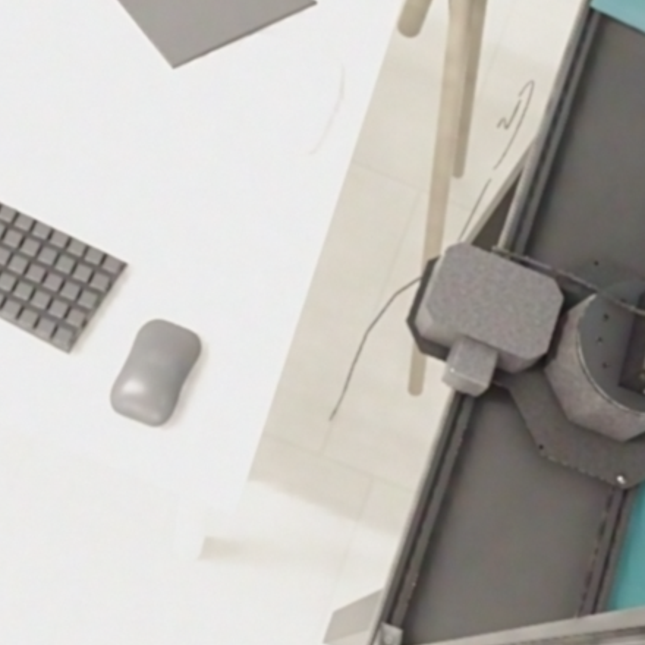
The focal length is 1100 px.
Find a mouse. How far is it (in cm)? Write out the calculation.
Location: (150, 402)
Opposite edges: (133, 420), (177, 324)
Apparent span = √((177 - 133)² + (420 - 324)²) = 106 px
Physical span ≈ 9.6 cm
Distance = focal length · physical span / apparent span = 1100 · 9.6 / 106 = 99.6 cm
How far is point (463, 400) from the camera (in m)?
1.000
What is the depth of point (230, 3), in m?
1.122
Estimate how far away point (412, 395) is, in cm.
177.4
